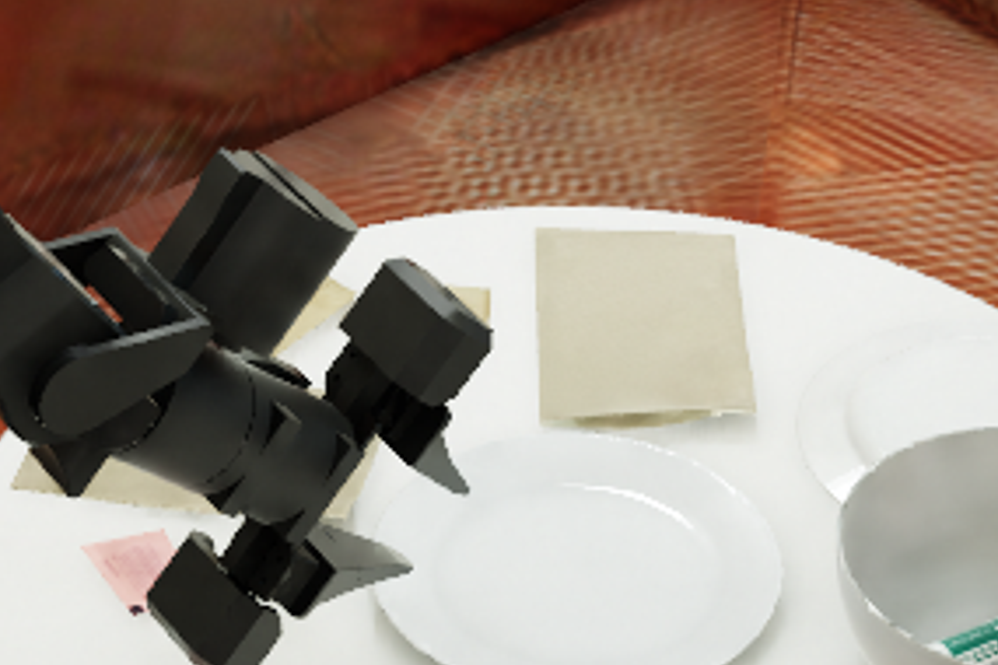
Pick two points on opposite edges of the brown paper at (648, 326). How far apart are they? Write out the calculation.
Real size ≈ 10.6 cm
Endpoints: (536, 330), (745, 324)
Size in pixels = √((745 − 536)² + (330 − 324)²) = 209 px
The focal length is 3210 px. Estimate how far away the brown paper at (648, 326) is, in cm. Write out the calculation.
Depth = focal length × real size ÷ size in pixels = 3210 × 10.6 ÷ 209 = 162.8 cm
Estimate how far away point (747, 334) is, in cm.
163.0
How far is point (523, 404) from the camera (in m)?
1.59
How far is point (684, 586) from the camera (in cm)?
148.4
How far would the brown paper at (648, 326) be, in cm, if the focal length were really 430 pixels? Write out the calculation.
Depth = focal length × real size ÷ size in pixels = 430 × 10.6 ÷ 209 = 21.8 cm
